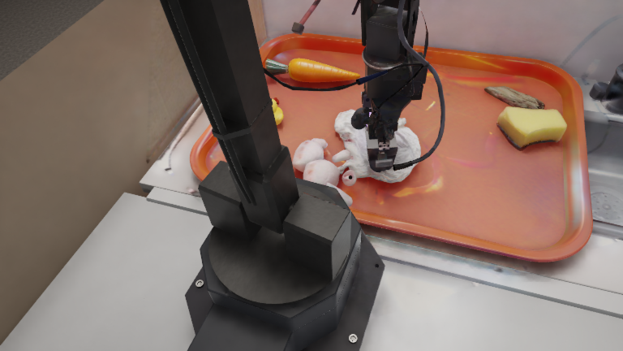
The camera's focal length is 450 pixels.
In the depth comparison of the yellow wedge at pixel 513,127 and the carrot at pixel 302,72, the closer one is the yellow wedge.
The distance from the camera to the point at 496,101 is 0.545 metres.
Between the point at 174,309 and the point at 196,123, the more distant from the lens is the point at 196,123.
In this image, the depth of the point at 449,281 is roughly 0.408 metres.
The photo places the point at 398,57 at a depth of 0.396 metres.
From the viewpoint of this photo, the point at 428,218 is 0.440 metres away.
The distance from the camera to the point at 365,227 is 0.445 metres.
